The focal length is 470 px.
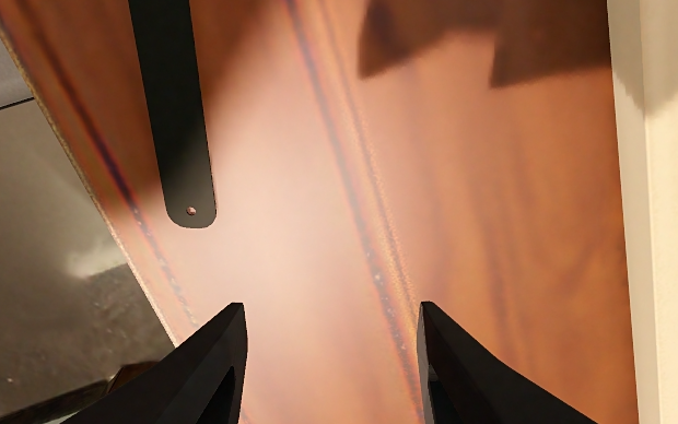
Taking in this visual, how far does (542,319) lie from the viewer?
0.21 m

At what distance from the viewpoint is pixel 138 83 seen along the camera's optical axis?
17.7 cm

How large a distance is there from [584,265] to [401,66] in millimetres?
112

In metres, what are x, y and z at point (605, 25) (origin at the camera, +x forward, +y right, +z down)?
(0.154, 0.088, -0.061)

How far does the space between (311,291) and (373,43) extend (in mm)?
109

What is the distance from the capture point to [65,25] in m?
0.17

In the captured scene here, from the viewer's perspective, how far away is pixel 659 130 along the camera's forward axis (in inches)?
5.73

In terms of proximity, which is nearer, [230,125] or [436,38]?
[436,38]

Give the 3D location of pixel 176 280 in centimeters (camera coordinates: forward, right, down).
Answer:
(21.6, -7.4, 3.1)

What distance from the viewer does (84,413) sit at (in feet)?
0.21

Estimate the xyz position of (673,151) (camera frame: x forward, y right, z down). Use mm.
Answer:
(148, 105, -19)

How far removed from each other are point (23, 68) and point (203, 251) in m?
0.10

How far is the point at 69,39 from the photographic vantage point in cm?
17.2

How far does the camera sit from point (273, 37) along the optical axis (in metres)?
0.17

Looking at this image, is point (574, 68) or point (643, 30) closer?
point (643, 30)

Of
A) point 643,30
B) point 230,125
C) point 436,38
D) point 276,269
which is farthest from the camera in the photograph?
point 276,269

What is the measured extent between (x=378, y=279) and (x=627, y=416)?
0.14m

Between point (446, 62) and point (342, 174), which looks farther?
point (342, 174)

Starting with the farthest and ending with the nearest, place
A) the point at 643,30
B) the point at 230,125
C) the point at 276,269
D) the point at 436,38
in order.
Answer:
the point at 276,269
the point at 230,125
the point at 436,38
the point at 643,30

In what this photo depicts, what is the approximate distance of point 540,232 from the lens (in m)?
0.19

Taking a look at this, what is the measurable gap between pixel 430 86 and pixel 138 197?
0.13 m

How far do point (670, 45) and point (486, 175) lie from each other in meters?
0.07

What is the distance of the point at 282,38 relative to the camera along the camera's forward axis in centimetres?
16.5
